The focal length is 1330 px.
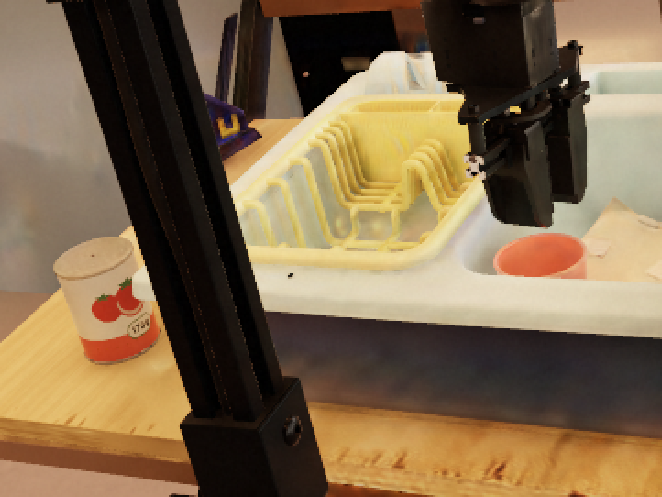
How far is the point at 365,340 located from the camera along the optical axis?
62.5 centimetres

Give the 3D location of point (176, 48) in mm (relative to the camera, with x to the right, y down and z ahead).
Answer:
(-38, -50, 332)

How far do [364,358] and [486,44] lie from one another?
6.24 inches

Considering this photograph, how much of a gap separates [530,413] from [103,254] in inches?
10.70

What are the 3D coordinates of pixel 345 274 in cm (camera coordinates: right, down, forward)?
(0.7, 1.2, 61.2)

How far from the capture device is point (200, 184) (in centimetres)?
35.1

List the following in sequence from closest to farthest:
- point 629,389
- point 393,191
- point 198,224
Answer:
point 198,224 → point 629,389 → point 393,191

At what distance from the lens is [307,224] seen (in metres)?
0.748

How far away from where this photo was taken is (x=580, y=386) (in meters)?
0.581

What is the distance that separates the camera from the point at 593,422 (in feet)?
1.932

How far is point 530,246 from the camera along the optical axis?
2.059 ft

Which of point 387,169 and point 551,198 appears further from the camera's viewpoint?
point 387,169

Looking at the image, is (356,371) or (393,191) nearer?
(356,371)

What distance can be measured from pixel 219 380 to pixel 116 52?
96 millimetres

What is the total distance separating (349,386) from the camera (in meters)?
0.646

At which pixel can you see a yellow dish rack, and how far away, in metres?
[428,145], 0.735 metres

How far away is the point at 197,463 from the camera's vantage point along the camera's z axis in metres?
0.379

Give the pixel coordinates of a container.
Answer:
(121, 338)

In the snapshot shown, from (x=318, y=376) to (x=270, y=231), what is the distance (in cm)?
8.8
